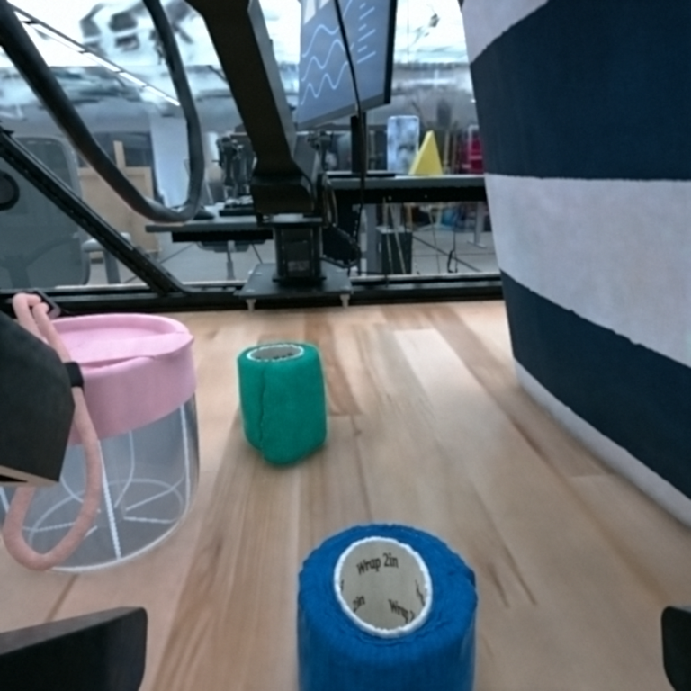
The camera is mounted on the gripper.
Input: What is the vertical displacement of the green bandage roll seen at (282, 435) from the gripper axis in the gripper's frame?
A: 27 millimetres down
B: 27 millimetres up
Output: B
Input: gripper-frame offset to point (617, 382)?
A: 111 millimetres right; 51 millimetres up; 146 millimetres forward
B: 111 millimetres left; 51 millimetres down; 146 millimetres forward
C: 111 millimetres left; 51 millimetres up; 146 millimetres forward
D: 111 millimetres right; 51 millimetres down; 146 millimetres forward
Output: A
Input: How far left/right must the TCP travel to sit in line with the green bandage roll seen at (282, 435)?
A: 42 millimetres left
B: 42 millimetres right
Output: A
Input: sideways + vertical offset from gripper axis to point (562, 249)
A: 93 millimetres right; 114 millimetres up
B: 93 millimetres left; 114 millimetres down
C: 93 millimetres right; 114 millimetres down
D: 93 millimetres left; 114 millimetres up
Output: A
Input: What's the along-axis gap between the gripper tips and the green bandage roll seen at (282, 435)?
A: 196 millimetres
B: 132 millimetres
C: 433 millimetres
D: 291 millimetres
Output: A
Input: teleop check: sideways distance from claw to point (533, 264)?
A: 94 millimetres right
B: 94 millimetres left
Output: A
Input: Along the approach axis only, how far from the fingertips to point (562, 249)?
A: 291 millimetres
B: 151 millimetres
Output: B
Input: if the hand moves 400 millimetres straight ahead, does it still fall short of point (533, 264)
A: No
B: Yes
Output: A
